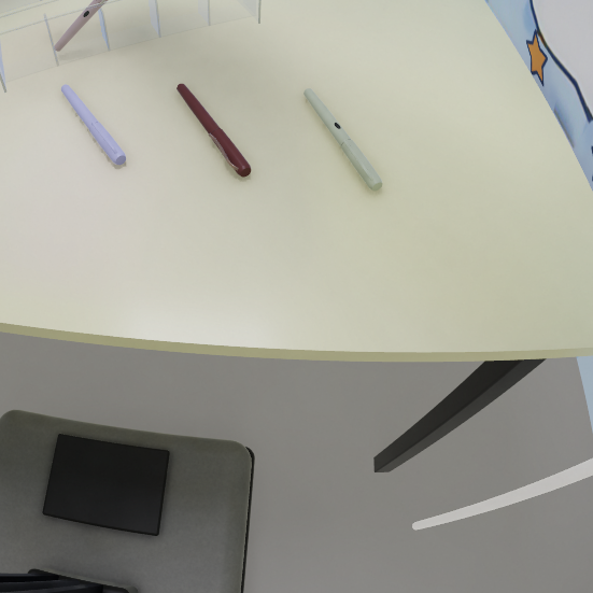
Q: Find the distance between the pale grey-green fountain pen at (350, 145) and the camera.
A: Approximately 43.8 centimeters.
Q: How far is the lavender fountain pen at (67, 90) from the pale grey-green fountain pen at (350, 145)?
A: Roughly 29.1 centimeters in a straight line.
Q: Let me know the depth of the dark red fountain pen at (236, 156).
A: I'd say 41.7 centimeters.
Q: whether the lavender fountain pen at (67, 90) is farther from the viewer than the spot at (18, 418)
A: No
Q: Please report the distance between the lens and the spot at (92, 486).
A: It's 76.2 centimeters away.
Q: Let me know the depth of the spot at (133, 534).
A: 74.1 centimeters, roughly.
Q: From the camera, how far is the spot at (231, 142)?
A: Looks like 42.7 centimeters.
